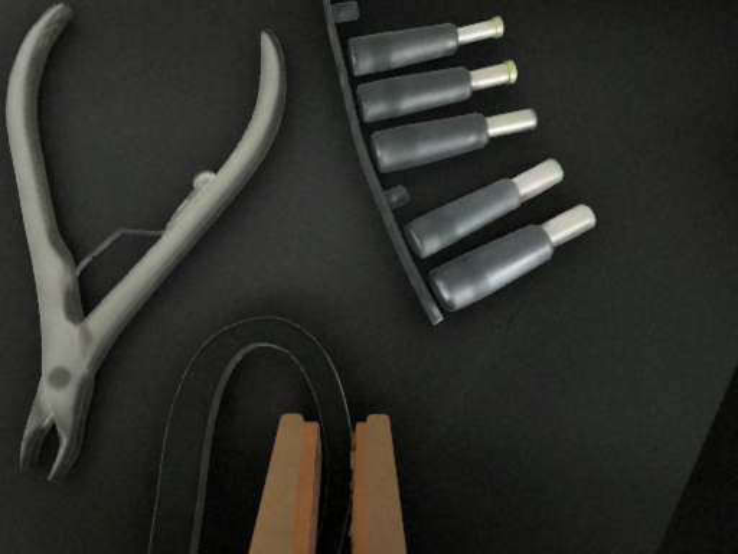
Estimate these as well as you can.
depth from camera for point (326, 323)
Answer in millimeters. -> roughly 134 mm
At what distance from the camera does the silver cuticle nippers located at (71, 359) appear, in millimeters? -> roughly 127 mm
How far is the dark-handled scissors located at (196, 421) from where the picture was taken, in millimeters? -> roughly 111 mm
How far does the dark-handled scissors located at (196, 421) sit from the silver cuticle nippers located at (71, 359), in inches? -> roughly 1.5 in
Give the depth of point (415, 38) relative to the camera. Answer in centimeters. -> roughly 14.1 cm
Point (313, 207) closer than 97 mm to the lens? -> no
